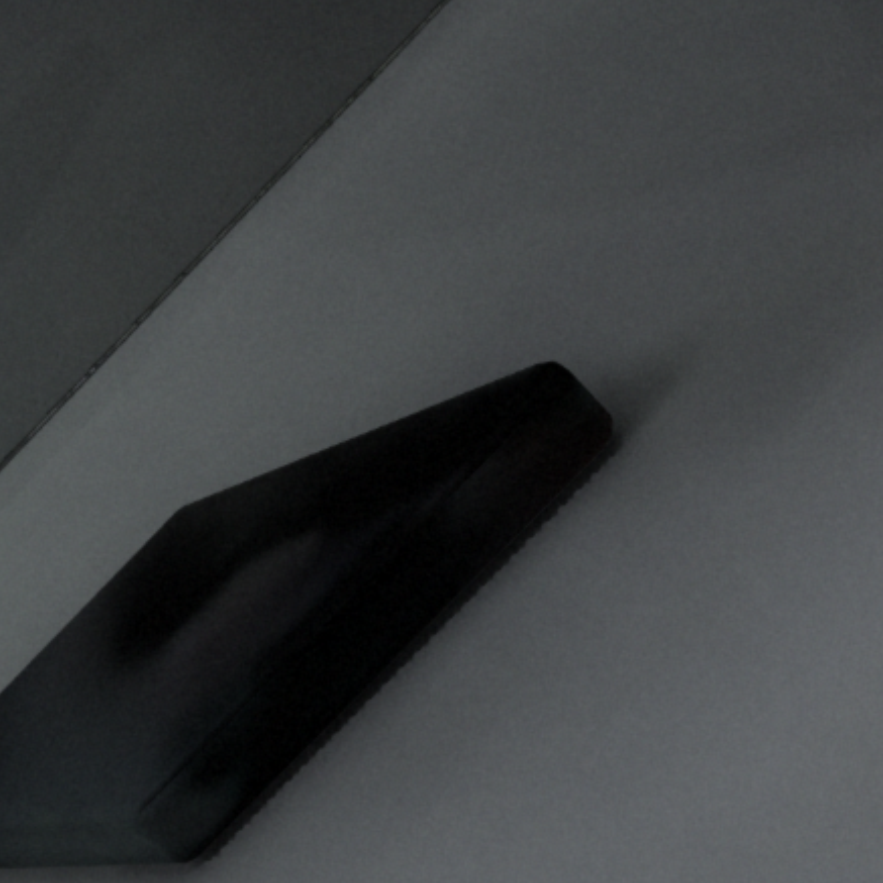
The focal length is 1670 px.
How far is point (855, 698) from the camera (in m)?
0.209
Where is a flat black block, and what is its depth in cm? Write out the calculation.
Pixel: (245, 619)
Opposite edges: (4, 868), (485, 384)
Size in the image = √((485 - 4)² + (868 - 384)²) = 682 px
Physical size ≈ 12.4 cm
Depth = focal length × physical size / size in the image = 1670 × 12.4 / 682 = 30.4 cm
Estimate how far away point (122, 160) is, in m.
0.426
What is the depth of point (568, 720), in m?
0.242
